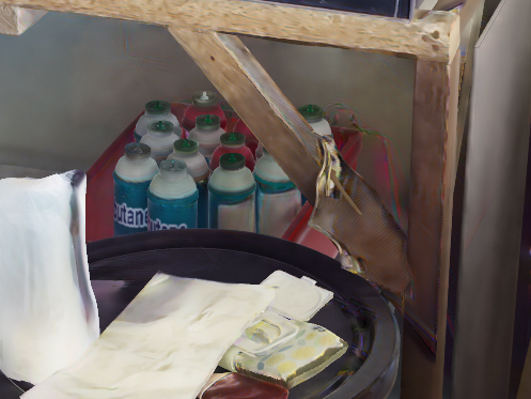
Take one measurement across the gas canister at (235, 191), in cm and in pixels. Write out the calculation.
Real size ~ 6.1 cm
Endpoints: (208, 191), (255, 192)
Size in the image = sqrt((255 - 208)**2 + (192 - 191)**2) = 47 px
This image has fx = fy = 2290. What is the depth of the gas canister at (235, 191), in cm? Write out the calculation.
Depth = focal length * real size / size in the image = 2290 * 6.1 / 47 = 297.2 cm
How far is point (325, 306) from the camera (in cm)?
264.0
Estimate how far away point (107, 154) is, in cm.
306.9
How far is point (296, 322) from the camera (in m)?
2.527
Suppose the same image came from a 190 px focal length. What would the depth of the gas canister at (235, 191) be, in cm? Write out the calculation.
Depth = focal length * real size / size in the image = 190 * 6.1 / 47 = 24.7 cm
